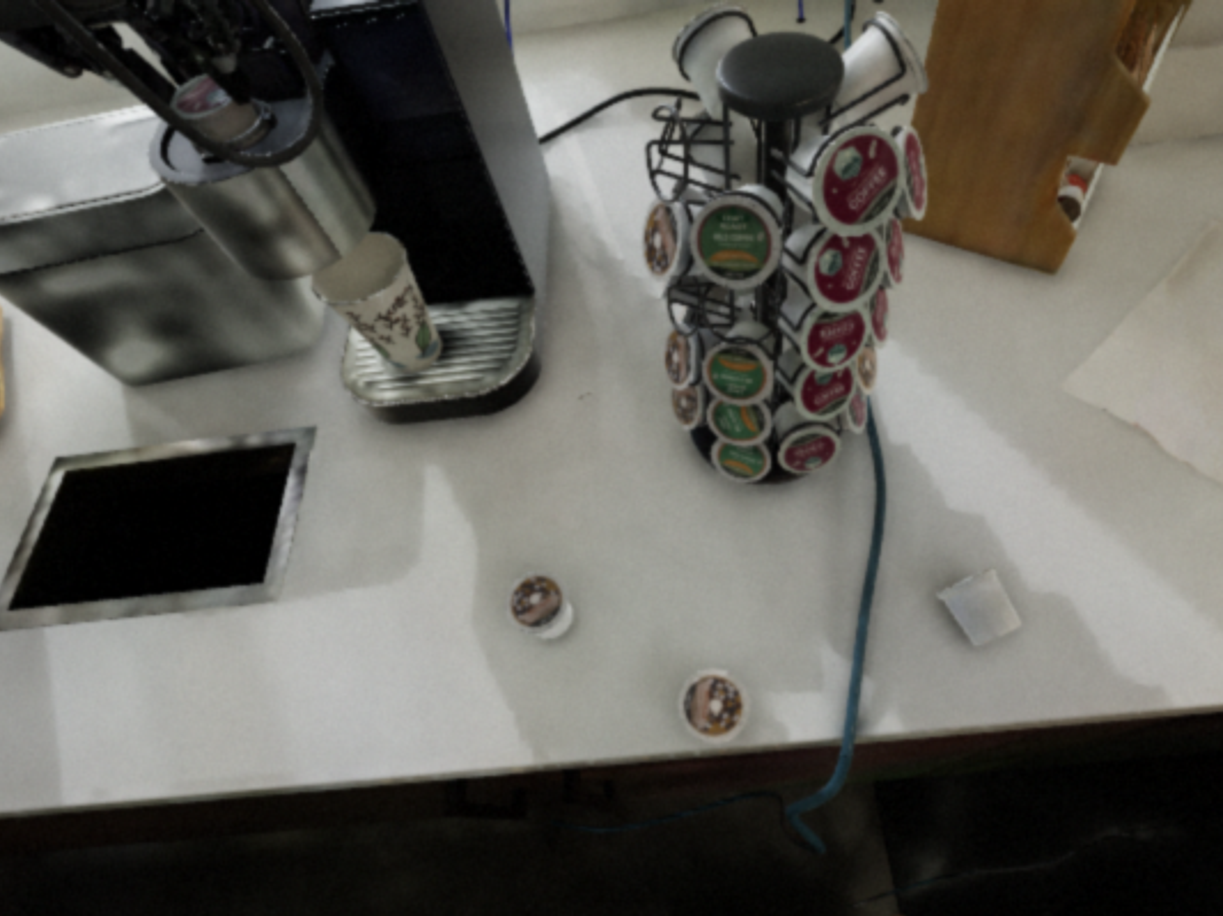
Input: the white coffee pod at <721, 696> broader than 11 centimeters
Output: nope
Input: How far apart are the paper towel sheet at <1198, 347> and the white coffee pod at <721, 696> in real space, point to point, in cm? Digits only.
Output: 55.1
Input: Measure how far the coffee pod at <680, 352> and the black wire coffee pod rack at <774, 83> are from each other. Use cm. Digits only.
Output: 20.2
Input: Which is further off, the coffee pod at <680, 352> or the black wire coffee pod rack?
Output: coffee pod
